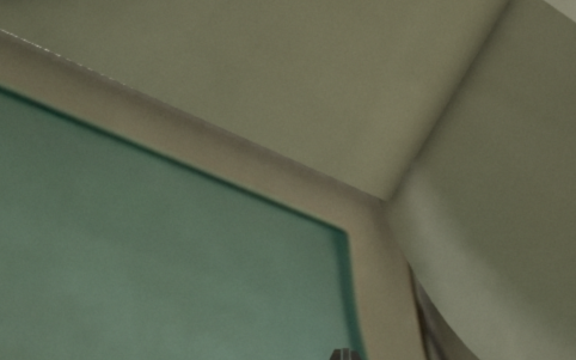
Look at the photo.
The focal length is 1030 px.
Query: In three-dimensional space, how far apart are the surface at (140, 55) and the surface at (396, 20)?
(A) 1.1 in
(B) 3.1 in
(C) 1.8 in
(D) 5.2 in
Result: (D)
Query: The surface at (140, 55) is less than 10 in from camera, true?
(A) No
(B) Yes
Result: (A)
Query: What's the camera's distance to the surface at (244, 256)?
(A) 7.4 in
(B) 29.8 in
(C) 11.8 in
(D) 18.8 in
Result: (D)
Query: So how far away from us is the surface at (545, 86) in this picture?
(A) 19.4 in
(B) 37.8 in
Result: (A)
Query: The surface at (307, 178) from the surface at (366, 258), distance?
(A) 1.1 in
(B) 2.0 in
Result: (B)
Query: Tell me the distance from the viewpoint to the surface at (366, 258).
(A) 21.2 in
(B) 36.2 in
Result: (A)
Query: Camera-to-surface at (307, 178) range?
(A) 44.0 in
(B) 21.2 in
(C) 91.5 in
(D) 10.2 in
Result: (B)
